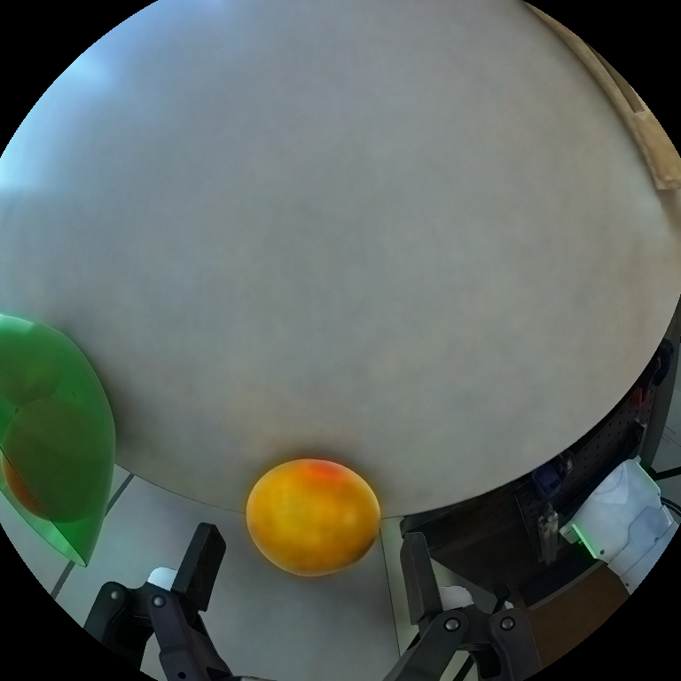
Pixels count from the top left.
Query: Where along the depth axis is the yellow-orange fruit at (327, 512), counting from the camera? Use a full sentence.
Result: The yellow-orange fruit at (327, 512) lies at roughly 8.2 centimeters from the camera.
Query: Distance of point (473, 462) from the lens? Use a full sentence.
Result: The image puts point (473, 462) at a depth of 13.4 centimeters.
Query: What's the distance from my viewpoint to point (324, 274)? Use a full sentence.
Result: The distance between the lens and point (324, 274) is 10.1 centimeters.
